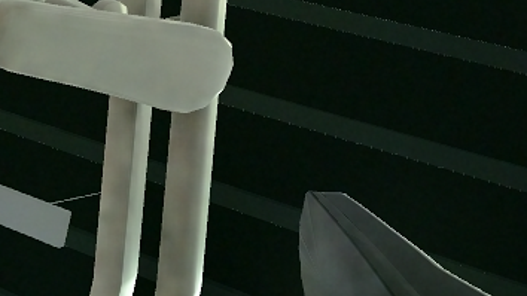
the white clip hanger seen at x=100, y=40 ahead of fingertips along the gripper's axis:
20 millimeters
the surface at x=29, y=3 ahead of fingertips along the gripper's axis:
17 millimeters
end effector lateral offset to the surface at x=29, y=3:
left: 10 millimeters
